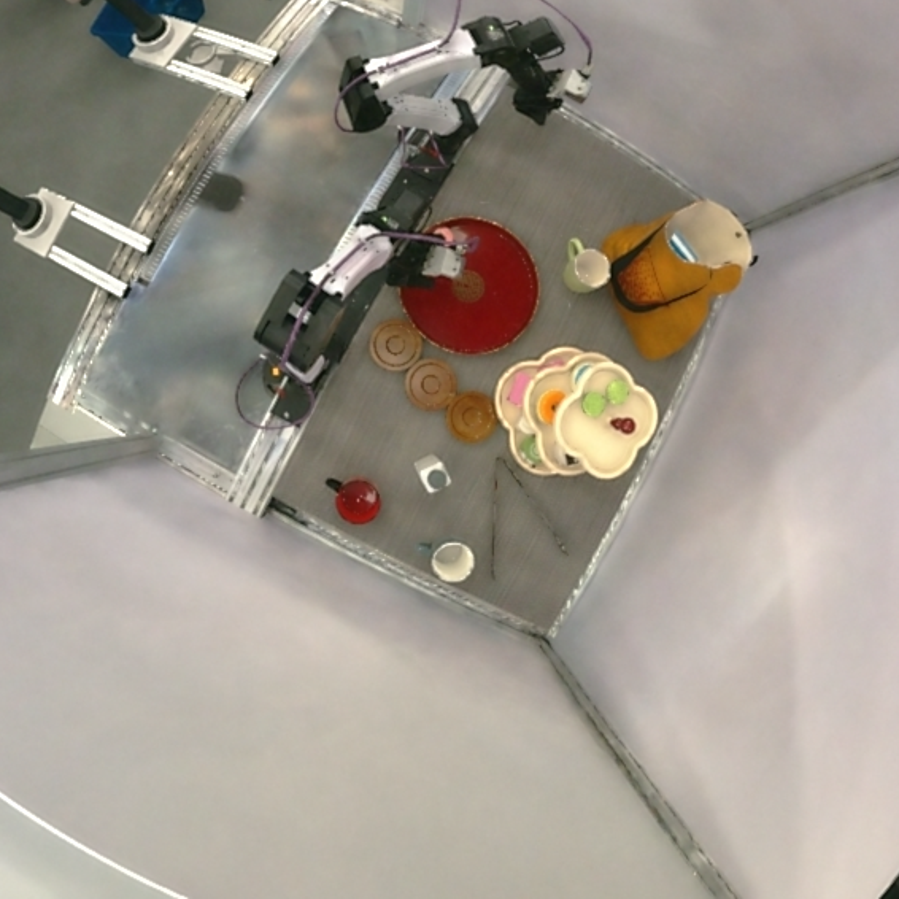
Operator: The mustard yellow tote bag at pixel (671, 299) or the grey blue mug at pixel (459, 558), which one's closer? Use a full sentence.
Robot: Of the grey blue mug at pixel (459, 558) and the mustard yellow tote bag at pixel (671, 299), the one in front from the camera's view is the mustard yellow tote bag.
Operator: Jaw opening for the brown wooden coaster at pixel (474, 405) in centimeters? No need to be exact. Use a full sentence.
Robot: The true width of the brown wooden coaster at pixel (474, 405) is 11 cm.
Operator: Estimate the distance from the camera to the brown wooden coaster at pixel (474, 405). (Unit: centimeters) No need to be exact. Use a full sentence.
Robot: The distance from the camera to the brown wooden coaster at pixel (474, 405) is 116 cm.
